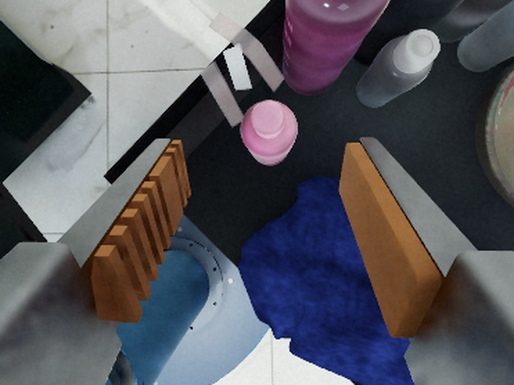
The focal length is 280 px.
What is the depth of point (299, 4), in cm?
13.6
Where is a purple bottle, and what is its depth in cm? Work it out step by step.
Location: (315, 45)
Edges: (285, 4), (371, 28)
Apparent size = √((371 - 285)² + (28 - 4)²) = 89 px
Real size ≈ 4.6 cm
Distance from the camera = focal length × real size / apparent size = 280 × 4.6 / 89 = 14.5 cm
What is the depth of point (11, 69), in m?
0.782
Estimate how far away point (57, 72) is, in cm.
85.5
